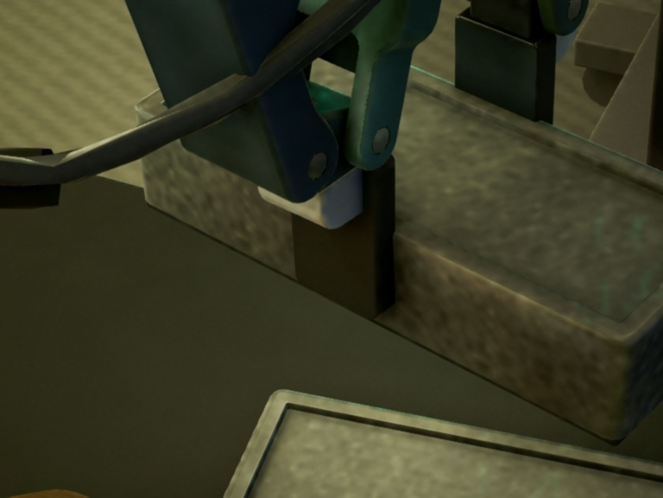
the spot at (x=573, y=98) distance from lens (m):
1.872
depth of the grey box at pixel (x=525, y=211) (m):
0.372
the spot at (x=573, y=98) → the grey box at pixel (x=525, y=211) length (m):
1.520
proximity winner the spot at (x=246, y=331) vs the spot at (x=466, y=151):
spot at (x=466, y=151)
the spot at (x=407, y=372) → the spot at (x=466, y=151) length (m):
0.147
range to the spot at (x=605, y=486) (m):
0.454
